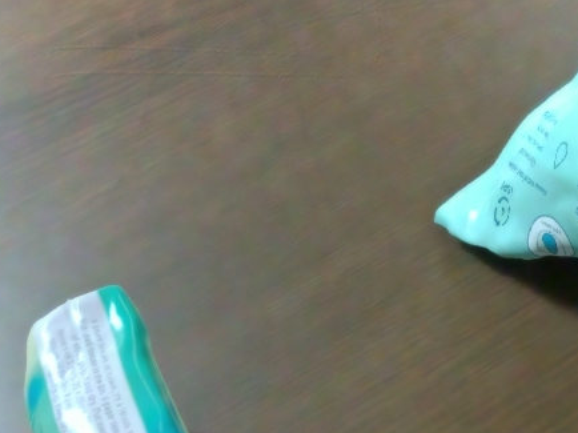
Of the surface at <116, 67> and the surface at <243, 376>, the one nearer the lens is the surface at <243, 376>.
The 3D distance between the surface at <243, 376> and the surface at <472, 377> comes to 6 centimetres.
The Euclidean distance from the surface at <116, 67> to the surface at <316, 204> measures 10 centimetres.
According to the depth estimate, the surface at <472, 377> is 30 centimetres from the camera.
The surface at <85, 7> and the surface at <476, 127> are 16 centimetres apart.
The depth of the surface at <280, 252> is 34 centimetres.
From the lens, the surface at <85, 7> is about 44 centimetres away.
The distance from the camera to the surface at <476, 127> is 35 centimetres.
